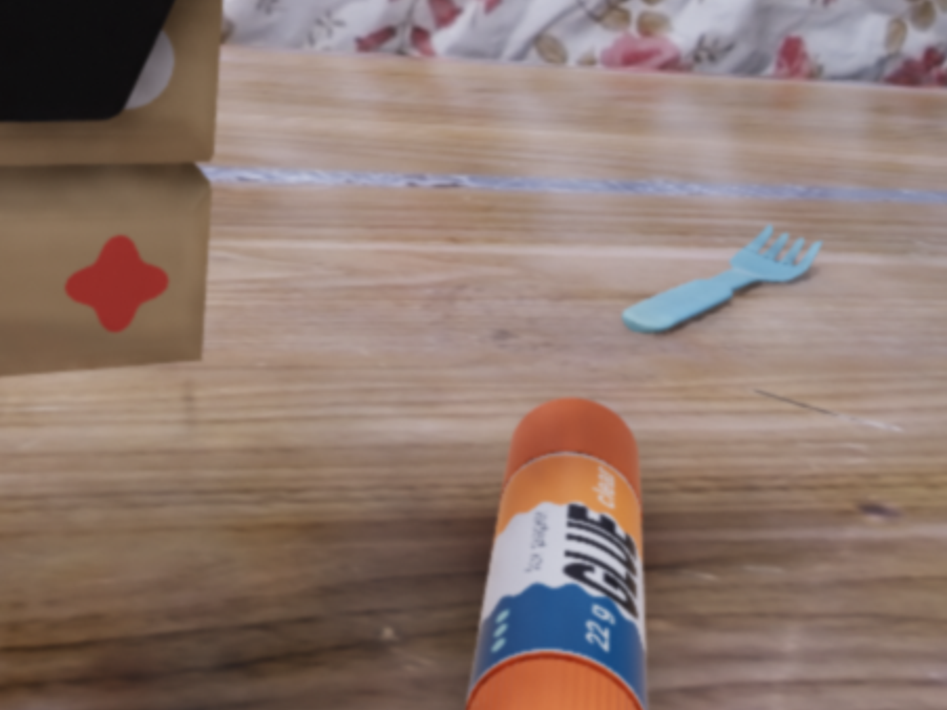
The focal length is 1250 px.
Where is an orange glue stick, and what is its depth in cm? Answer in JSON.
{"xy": [536, 666], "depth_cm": 17.8}
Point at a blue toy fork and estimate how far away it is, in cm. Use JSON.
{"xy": [672, 311], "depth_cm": 37.8}
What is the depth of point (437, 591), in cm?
23.7
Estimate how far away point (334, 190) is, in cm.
47.9
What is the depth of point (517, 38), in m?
0.782
